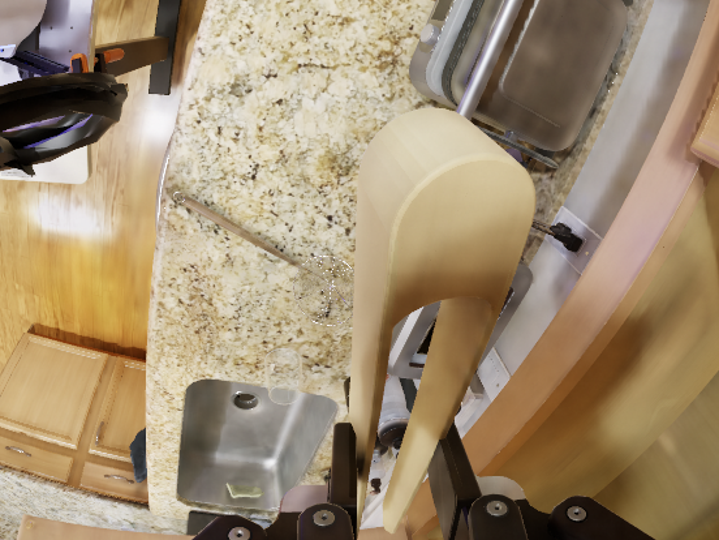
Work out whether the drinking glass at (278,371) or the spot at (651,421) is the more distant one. The drinking glass at (278,371)
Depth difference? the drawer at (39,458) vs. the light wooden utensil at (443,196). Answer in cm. 114.1 cm
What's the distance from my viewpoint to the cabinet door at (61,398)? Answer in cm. 147.5 cm
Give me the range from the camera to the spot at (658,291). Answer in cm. 24.3 cm
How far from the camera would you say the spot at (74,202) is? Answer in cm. 146.6 cm
